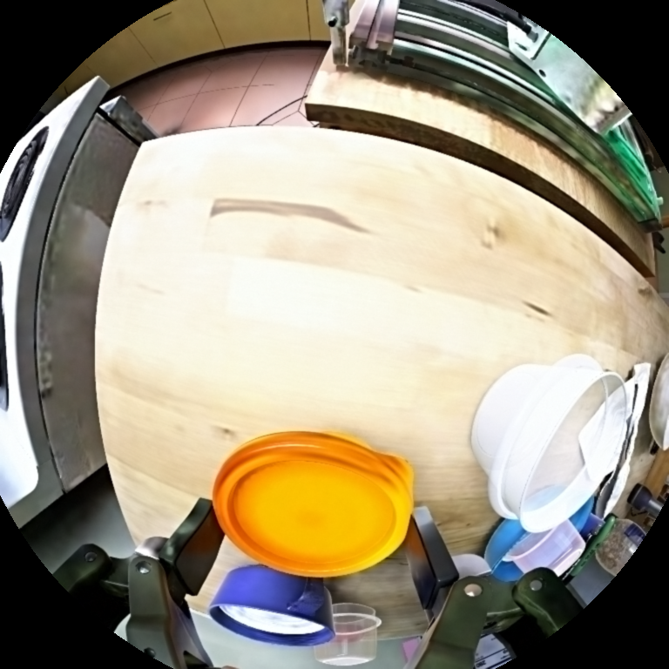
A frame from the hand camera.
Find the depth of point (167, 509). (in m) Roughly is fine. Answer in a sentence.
Point (167, 509) sits 0.14 meters from the camera.
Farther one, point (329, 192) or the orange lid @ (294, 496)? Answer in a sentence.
Comparing how far point (329, 192) and the orange lid @ (294, 496) are from the camera, the farther is point (329, 192).
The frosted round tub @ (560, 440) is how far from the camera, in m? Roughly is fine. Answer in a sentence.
Looking through the camera, the frosted round tub @ (560, 440) is about 0.11 meters away.
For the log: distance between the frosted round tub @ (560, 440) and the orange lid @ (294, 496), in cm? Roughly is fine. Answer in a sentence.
Measured point to point, the frosted round tub @ (560, 440) and the orange lid @ (294, 496) are 17 centimeters apart.
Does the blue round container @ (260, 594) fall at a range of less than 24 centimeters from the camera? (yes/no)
yes
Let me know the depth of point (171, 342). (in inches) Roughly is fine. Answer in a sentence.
The depth of point (171, 342) is 5 inches.
